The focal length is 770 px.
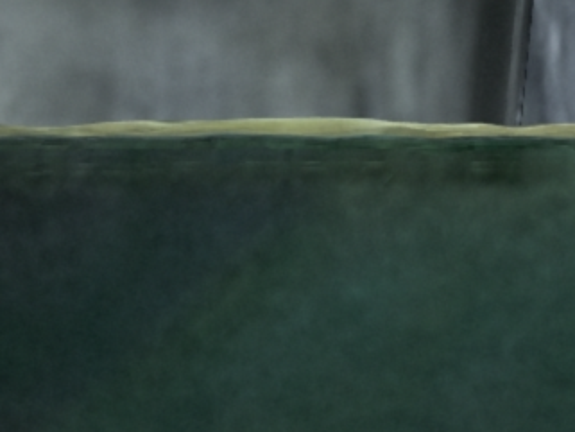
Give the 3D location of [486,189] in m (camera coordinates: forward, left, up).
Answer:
(0.052, -0.014, 0.002)

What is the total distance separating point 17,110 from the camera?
0.288 m

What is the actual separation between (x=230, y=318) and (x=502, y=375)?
0.066 ft

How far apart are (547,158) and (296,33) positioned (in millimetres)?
226

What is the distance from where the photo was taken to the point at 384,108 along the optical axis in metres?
0.269

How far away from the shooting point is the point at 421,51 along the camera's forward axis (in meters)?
0.259

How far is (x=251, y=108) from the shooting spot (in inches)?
10.90

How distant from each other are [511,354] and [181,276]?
0.080 feet

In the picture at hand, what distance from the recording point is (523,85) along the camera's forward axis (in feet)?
0.414

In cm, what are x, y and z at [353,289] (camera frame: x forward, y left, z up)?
(5.4, -0.5, -0.5)

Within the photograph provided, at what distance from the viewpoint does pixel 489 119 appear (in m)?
0.206

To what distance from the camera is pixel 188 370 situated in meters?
0.057

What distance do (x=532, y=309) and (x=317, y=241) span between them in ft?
0.053

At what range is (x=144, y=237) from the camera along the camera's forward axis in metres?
0.055

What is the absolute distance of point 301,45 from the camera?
0.885 ft

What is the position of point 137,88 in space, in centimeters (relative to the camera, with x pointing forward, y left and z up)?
(28.1, 5.2, 4.4)
